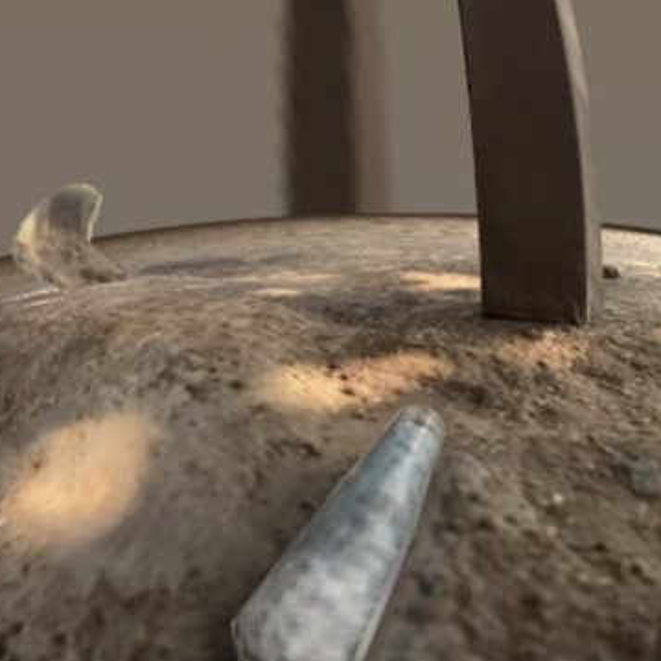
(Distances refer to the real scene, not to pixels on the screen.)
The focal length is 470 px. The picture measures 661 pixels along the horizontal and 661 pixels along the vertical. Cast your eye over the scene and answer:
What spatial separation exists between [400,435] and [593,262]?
0.185m

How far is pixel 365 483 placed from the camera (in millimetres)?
83

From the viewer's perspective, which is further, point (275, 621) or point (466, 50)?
point (466, 50)

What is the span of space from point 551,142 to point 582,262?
67 mm

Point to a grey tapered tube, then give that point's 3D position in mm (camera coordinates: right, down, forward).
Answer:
(334, 615), at (0, 37, 53)

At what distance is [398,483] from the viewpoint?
0.085 metres

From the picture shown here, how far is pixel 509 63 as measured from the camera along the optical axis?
0.216 meters

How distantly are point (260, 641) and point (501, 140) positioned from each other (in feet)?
0.800

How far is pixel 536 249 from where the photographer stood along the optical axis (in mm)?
222

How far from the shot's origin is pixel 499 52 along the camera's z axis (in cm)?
21.7

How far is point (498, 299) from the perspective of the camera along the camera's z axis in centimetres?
23.1

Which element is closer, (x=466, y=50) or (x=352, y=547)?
(x=352, y=547)

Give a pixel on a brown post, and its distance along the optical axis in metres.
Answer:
(518, 255), 0.226 metres

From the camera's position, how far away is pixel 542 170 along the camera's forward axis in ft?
0.713

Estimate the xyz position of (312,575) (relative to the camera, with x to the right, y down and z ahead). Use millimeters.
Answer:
(-3, 34, 59)

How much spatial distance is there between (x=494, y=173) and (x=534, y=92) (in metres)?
0.054

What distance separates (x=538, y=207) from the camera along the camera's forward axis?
22.0 centimetres

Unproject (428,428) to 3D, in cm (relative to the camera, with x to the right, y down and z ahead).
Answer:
(2.4, 2.4, 11.2)

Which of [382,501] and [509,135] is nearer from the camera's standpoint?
[382,501]
